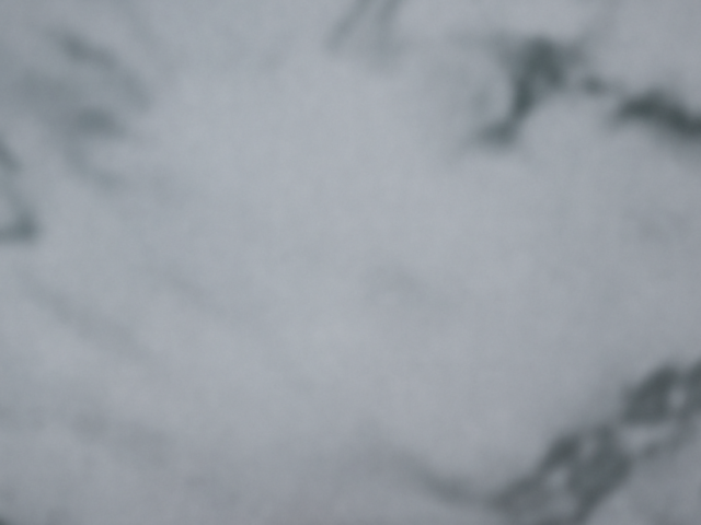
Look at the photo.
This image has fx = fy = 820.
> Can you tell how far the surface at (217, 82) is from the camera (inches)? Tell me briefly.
Maybe 3.9 inches.
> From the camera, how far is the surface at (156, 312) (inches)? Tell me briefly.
3.9 inches from the camera.
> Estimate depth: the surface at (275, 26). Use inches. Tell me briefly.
Approximately 3.9 inches.
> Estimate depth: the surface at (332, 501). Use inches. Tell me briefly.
The camera is 3.8 inches from the surface at (332, 501).
